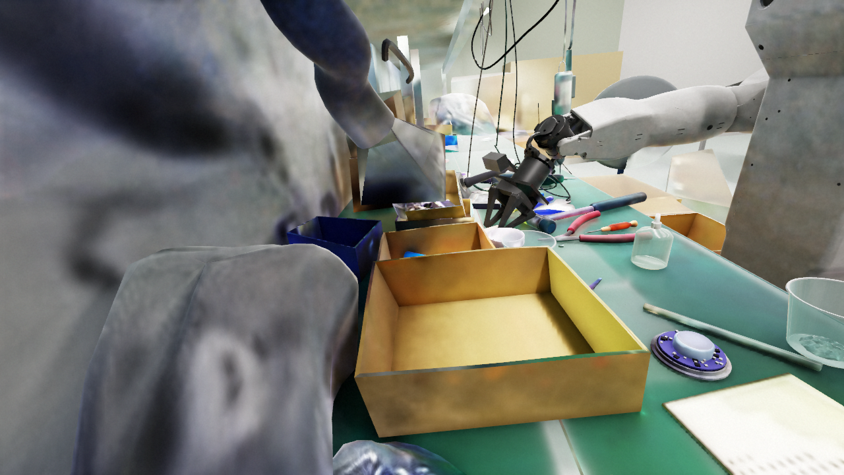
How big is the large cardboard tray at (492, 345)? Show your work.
Real span ≈ 23.2 cm
Opposite edges: (358, 350), (625, 323)
Apparent span = sqrt((625 - 358)^2 + (350 - 323)^2) = 268 px
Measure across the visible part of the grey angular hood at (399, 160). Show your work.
Real span ≈ 15.3 cm
Opposite edges: (357, 162), (445, 158)
Apparent span = sqrt((445 - 357)^2 + (162 - 158)^2) = 88 px
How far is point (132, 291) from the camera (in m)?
0.20
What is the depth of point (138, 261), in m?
0.23
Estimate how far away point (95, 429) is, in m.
0.16
